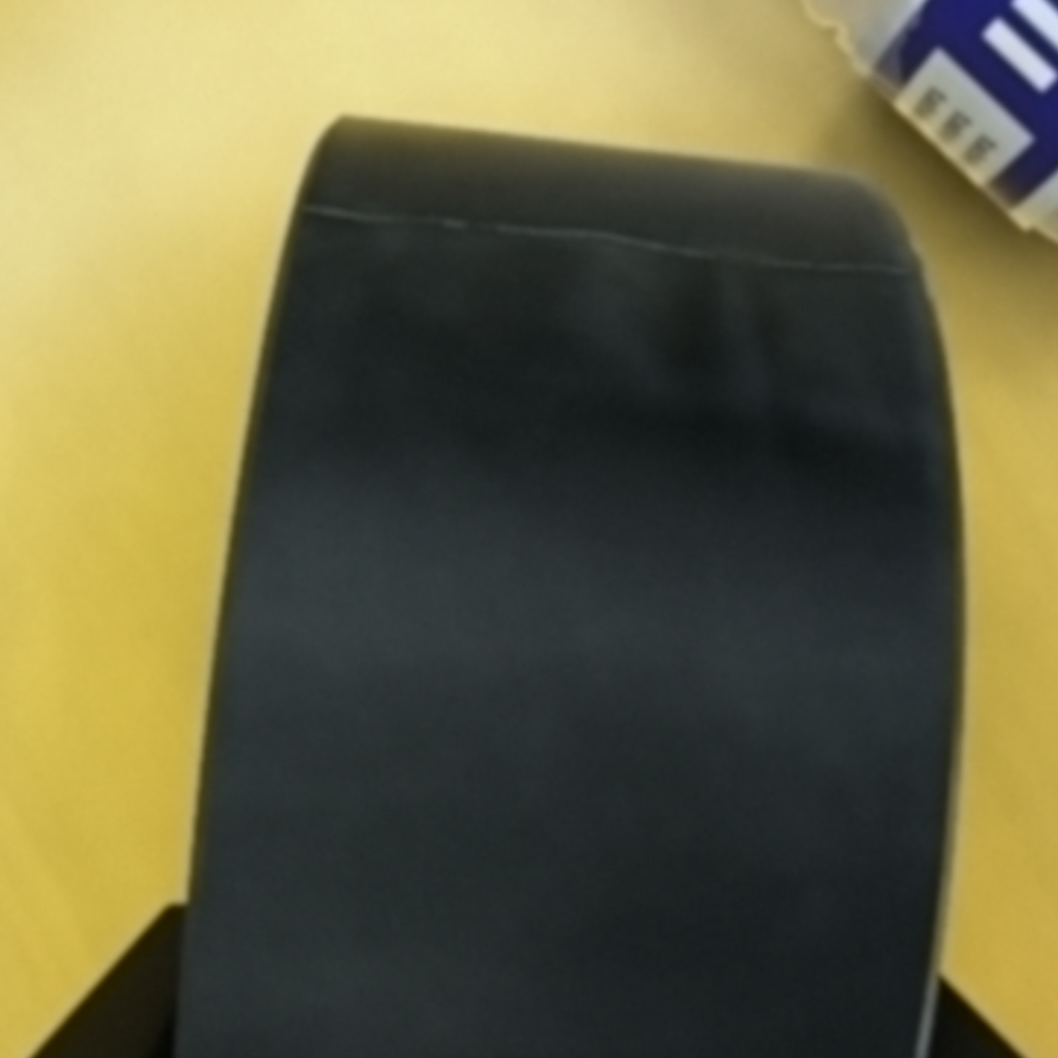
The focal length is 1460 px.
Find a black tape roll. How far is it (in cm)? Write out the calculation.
Position in the image: (510, 466)
Endpoints: (205, 731), (958, 807)
Size in the image = sqrt((958 - 205)^2 + (807 - 731)^2) = 757 px
Real size: about 4.9 cm
Depth = focal length * real size / size in the image = 1460 * 4.9 / 757 = 9.5 cm
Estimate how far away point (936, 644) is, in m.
0.10
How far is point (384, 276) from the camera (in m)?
0.10
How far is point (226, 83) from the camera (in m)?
0.25
